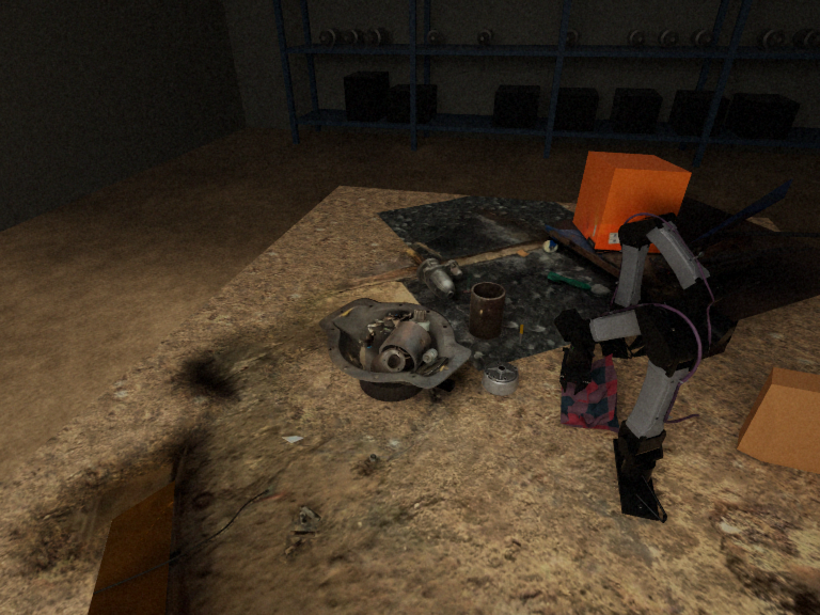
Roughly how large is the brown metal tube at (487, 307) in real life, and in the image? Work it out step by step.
Real span ≈ 19.1 cm
Edge pixels: (485, 339), (489, 281)
Span in the image = sqrt((489 - 485)^2 + (339 - 281)^2) = 58 px
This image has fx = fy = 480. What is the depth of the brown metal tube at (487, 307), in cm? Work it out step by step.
Distance from the camera = focal length * real span / span in the image = 480 * 19.1 / 58 = 158.1 cm
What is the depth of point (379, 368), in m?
1.24
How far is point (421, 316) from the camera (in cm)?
137.8
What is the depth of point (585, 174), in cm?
193.8
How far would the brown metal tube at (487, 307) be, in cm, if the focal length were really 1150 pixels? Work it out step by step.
Distance from the camera = focal length * real span / span in the image = 1150 * 19.1 / 58 = 378.7 cm
